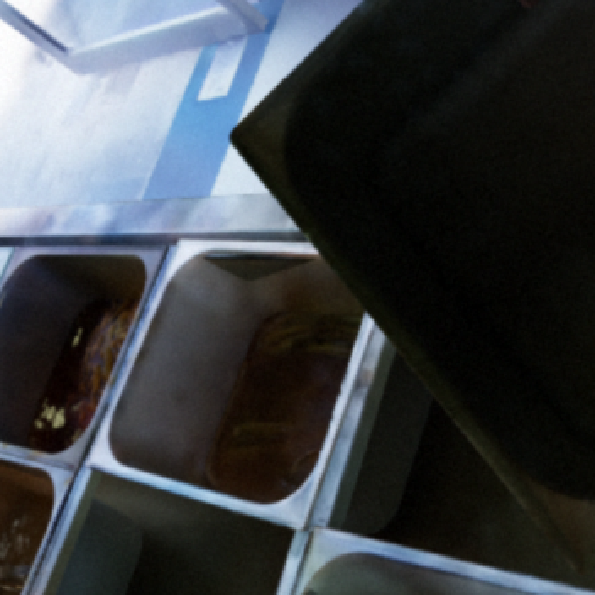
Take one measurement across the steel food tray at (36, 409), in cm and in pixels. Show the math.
Real size ≈ 26.6 cm
Edge pixels: (4, 454), (88, 245)
Size in pixels = √((88 − 4)² + (454 − 245)²) = 225 px
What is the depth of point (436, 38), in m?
0.70
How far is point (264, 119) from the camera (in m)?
0.65
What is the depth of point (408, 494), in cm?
102.5
